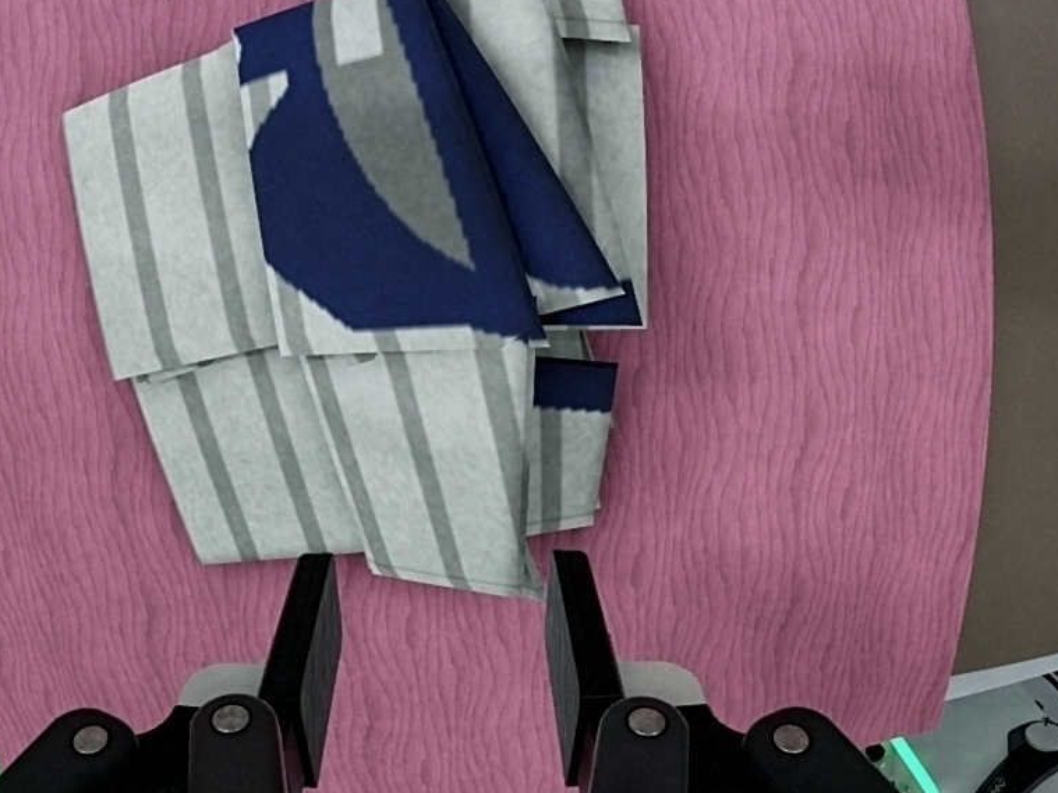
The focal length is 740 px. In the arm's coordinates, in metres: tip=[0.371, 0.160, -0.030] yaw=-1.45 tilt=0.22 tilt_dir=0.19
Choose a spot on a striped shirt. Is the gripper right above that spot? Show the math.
Striped shirt: at (452, 205)
Spot straight below the gripper: (449, 491)
Gap right in the picture ≈ 0.001 m
Gap up in the picture ≈ 0.072 m
Picture right, in the arm's axes = (cos(yaw), sin(yaw)) = (cos(-1.45), sin(-1.45)) = (0.121, -0.993)
Picture up, in the arm's axes = (-sin(yaw), cos(yaw)) = (0.993, 0.121)
Move = gap right · picture right + gap up · picture up = 0.001 · (0.121, -0.993) + 0.072 · (0.993, 0.121) = (0.072, 0.008) m
Goal = tip + move = (0.371, 0.160) + (0.072, 0.008) = (0.443, 0.168) m
Length of the move = √(0.072² + 0.008²) = 0.072 m
Lined up (within 0.02 m)? 0.072 ≥ 0.02, so no
